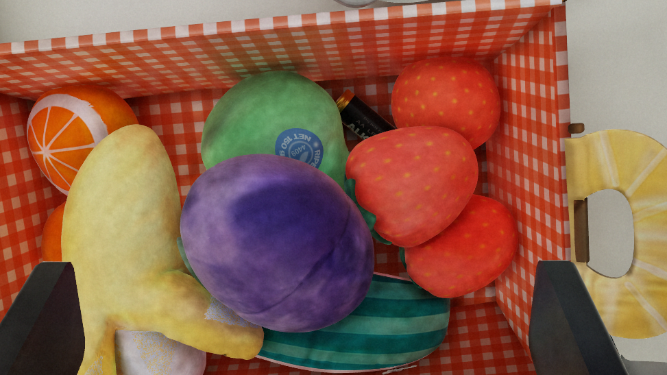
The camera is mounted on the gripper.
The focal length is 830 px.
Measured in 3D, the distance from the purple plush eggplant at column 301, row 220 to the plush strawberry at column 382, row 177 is 43 millimetres.
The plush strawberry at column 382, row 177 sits 328 millimetres from the camera.
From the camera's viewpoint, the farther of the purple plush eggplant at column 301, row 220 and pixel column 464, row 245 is pixel column 464, row 245.
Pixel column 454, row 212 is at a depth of 343 millimetres.
